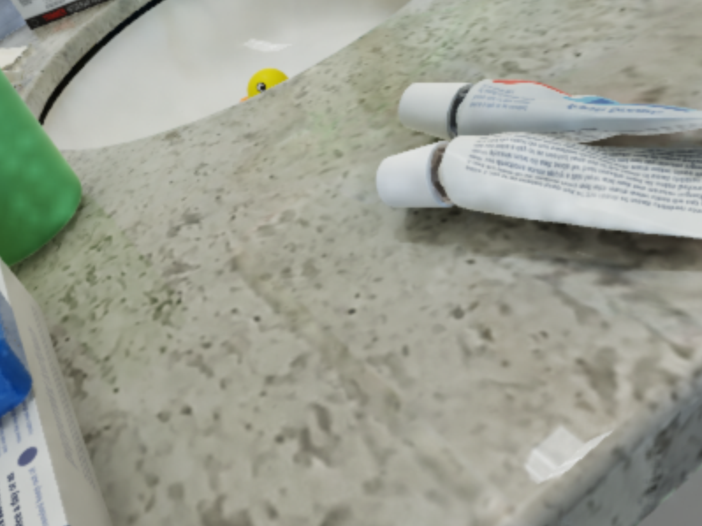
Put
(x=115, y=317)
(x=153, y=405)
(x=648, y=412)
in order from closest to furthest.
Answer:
(x=648, y=412) < (x=153, y=405) < (x=115, y=317)

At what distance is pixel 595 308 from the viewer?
6.33 inches

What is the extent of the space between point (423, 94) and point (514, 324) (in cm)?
8.5

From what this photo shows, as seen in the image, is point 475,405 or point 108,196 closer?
point 475,405

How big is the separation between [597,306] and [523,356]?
0.064 ft

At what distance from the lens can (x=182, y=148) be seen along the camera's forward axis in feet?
1.047

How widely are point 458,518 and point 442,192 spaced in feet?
0.313

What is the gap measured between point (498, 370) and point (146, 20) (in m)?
0.627

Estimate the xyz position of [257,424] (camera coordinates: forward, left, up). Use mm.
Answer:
(174, 24, -41)

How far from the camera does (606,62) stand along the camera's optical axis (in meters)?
0.230

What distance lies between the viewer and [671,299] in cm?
15.5

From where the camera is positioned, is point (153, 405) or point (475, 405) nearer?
point (475, 405)

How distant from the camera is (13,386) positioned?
16.5 cm

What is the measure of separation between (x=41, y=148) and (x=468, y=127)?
0.194 metres

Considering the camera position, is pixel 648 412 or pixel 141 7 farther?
pixel 141 7

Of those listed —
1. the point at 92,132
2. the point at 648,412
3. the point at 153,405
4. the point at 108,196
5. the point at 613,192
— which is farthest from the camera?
the point at 92,132

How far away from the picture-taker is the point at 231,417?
17.9cm

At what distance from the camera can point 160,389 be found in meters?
0.198

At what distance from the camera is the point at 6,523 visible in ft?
0.459

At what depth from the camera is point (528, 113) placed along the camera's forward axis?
188mm

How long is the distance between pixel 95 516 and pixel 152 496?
0.053 ft

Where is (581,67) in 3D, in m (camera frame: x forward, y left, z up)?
(0.233, -0.073, 0.063)

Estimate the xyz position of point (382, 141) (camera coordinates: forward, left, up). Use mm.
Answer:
(250, -11, 43)
